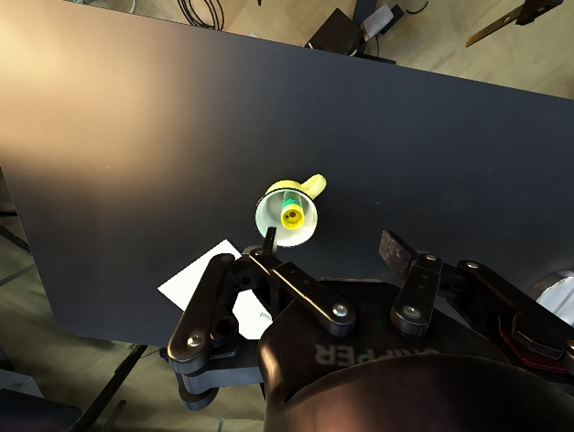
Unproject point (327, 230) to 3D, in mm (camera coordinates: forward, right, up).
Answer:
(384, 80, -29)

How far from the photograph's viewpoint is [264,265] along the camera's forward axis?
0.10 m

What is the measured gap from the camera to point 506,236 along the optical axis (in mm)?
382

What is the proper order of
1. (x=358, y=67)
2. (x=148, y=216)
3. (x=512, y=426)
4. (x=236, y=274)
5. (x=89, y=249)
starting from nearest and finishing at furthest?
(x=512, y=426), (x=236, y=274), (x=358, y=67), (x=148, y=216), (x=89, y=249)

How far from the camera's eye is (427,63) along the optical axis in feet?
2.90

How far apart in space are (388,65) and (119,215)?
539 mm

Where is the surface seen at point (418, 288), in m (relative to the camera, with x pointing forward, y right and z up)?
(0.082, 0.056, -0.031)

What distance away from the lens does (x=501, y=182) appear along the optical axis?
345 millimetres

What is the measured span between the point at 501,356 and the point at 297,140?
319mm

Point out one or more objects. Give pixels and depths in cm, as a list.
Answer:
- green glue stick [294, 204]: 25.7 cm

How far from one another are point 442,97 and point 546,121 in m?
0.17

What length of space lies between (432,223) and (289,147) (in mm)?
310

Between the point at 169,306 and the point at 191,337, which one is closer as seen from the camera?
the point at 191,337

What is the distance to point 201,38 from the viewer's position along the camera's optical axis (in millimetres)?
279

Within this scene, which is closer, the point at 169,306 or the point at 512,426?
the point at 512,426

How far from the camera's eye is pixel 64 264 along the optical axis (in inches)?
16.70

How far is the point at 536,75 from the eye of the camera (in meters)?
0.90

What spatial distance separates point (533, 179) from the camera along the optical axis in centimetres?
34.2
